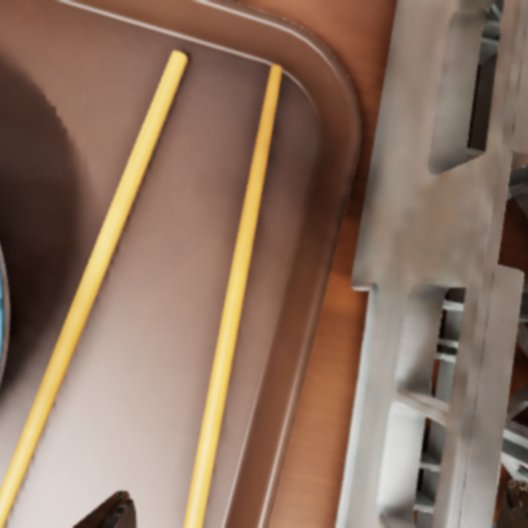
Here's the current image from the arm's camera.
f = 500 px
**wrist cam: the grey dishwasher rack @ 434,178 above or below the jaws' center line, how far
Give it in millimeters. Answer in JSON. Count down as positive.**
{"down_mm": -46}

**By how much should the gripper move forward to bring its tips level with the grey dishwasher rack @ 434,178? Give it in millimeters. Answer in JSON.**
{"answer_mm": 94}

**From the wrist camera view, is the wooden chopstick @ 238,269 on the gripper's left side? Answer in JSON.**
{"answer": true}

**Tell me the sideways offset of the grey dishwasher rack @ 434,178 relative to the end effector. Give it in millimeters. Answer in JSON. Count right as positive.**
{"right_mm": 44}

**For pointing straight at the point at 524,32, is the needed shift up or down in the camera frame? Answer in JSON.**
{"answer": "up"}

